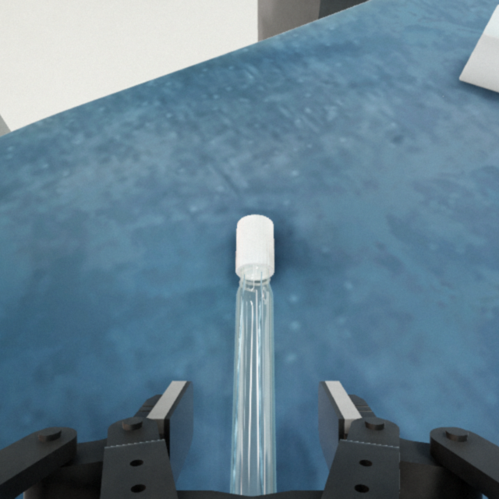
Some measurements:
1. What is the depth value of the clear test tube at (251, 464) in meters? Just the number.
0.156
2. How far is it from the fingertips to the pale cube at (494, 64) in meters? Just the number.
0.263
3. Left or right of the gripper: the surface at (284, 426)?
right
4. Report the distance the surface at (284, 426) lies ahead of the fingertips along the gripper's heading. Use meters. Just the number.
0.030
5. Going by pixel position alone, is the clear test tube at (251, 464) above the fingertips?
no
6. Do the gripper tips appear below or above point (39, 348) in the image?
below
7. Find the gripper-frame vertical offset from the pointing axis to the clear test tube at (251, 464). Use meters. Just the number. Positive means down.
+0.021
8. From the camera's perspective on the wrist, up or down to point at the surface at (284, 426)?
down
